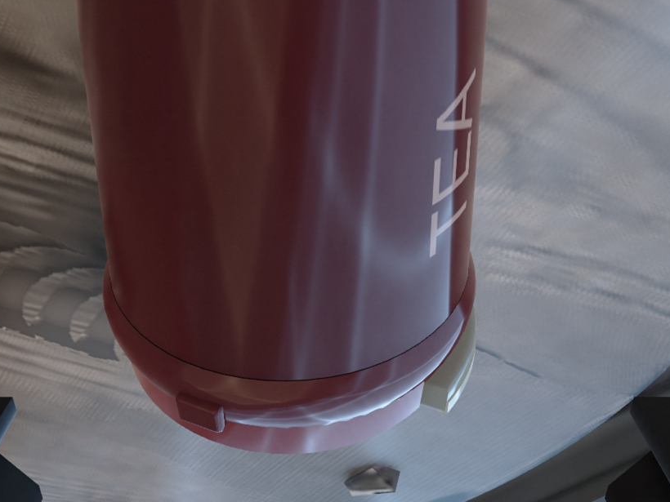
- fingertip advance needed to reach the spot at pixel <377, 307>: 17 mm
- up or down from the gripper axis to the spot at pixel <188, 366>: down
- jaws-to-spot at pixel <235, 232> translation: left: 14 mm; up: 19 mm; forward: 12 mm
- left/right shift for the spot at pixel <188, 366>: left: 26 mm
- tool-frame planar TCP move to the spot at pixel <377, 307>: right: 10 mm; up: 1 mm
